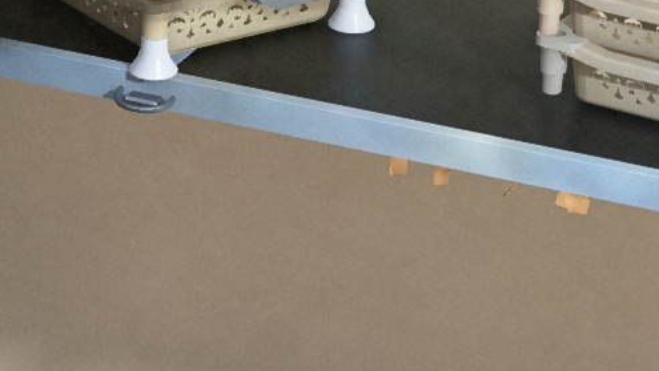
How far away from the viewer does point <368, 31> sit?
2.63 m

Looking at this photo, what's the depth of the white flared cone located at <161, 65>?
2.53 m

Between point <361, 31> and the white flared cone located at <161, 65>, what's the distance?
0.17 m

More than 1 m between the camera and point <85, 4>?
Yes

Depth estimate for point <361, 31>, please.
2.63 m

